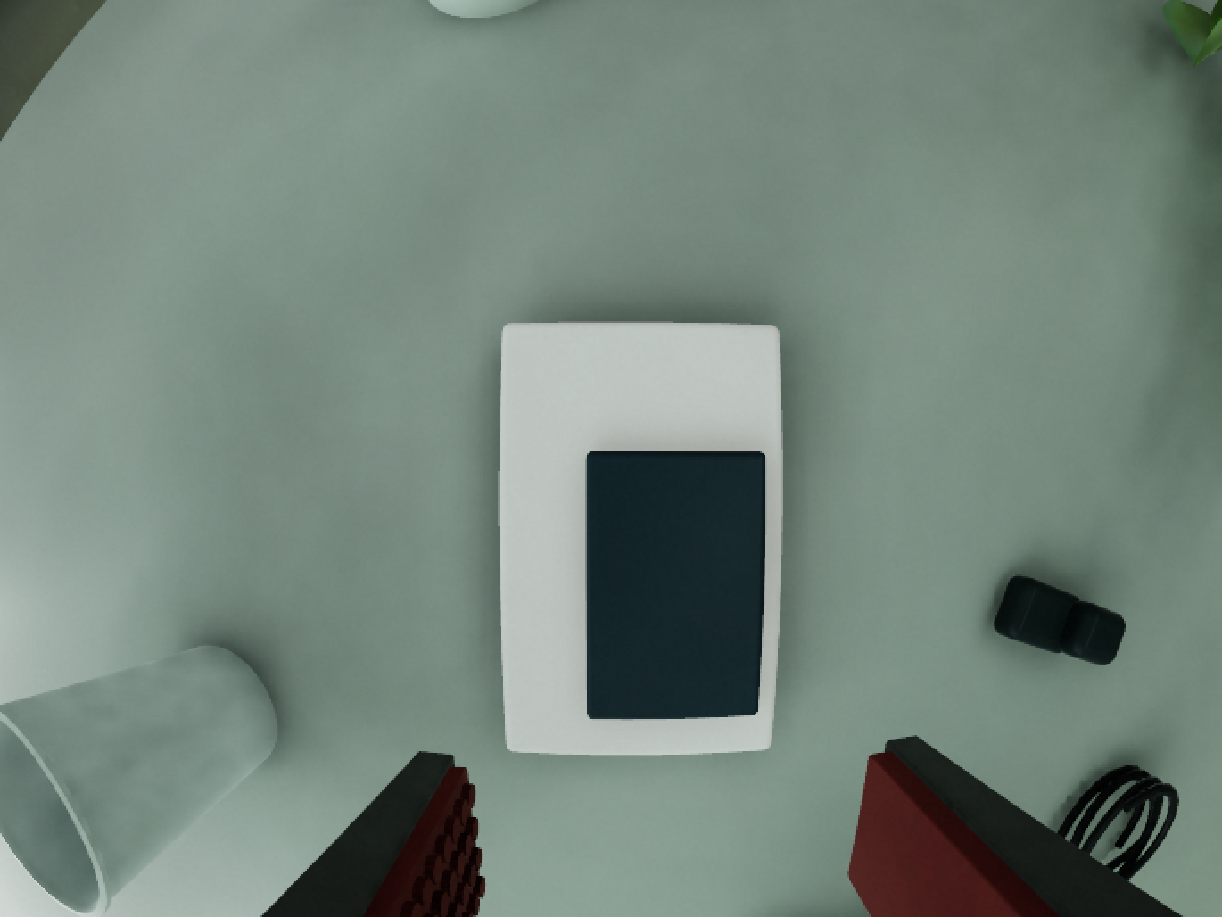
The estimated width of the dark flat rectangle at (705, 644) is 1.6 inches.
